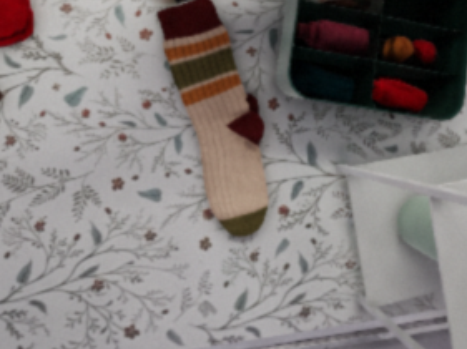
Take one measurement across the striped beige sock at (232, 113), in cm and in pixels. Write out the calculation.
Physical size ≈ 9.2 cm
Opposite edges: (193, 125), (258, 106)
Size in pixels = √((258 - 193)² + (125 - 106)²) = 68 px
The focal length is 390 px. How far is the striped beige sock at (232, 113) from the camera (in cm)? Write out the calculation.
Distance = focal length × physical size / size in pixels = 390 × 9.2 / 68 = 52.8 cm
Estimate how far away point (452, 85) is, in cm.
51.9
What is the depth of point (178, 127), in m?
0.526
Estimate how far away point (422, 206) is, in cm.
49.5
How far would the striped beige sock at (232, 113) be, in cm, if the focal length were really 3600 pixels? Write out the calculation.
Distance = focal length × physical size / size in pixels = 3600 × 9.2 / 68 = 487.1 cm
